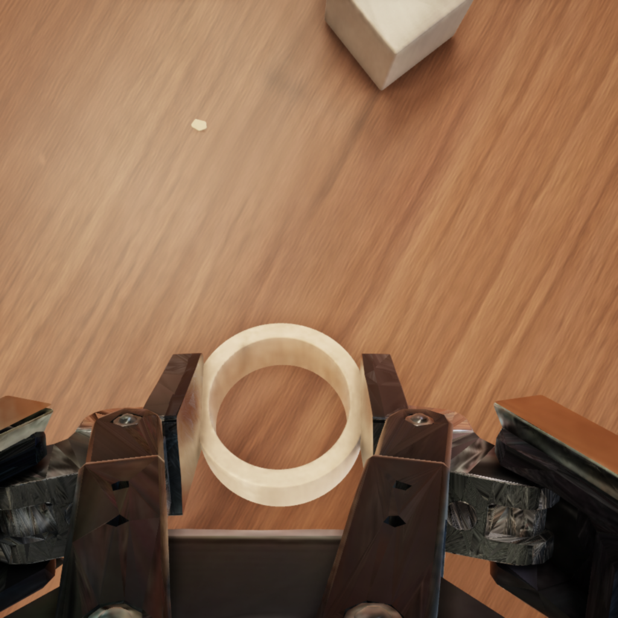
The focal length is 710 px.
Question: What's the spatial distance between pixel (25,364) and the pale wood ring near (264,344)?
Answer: 82 mm

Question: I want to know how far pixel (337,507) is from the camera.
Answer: 211 mm

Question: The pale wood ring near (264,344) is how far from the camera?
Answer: 174 mm

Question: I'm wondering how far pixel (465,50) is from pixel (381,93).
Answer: 29 mm

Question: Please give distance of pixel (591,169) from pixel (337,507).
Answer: 128 mm

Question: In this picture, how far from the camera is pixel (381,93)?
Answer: 217 mm

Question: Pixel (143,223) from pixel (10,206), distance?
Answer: 40 mm

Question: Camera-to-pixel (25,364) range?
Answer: 210 mm

